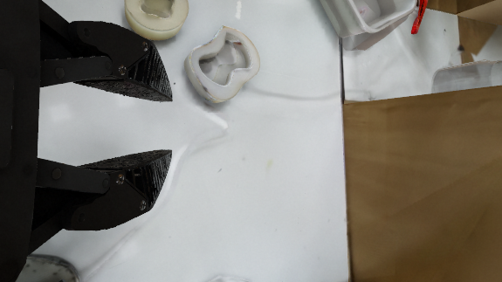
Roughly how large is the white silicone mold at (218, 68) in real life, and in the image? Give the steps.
True size ≈ 8.8 cm
Edges: (194, 87), (252, 42)
Apparent size = √((252 − 194)² + (87 − 42)²) = 73 px
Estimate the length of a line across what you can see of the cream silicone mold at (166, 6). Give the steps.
True size ≈ 6.6 cm
Edges: (124, 6), (189, 6)
Apparent size = 189 − 124 = 65 px
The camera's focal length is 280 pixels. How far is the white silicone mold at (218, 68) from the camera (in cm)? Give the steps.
Distance = focal length × true size ÷ apparent size = 280 × 8.8 ÷ 73 = 33.8 cm
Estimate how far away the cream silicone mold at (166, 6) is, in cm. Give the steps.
Distance = focal length × true size ÷ apparent size = 280 × 6.6 ÷ 65 = 28.4 cm
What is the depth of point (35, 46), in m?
0.071
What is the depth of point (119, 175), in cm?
12.4
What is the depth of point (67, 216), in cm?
9.9
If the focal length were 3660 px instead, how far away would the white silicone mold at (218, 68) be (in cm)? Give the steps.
Distance = focal length × true size ÷ apparent size = 3660 × 8.8 ÷ 73 = 441.2 cm
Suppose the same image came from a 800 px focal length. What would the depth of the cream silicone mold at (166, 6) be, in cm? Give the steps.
Distance = focal length × true size ÷ apparent size = 800 × 6.6 ÷ 65 = 81.2 cm
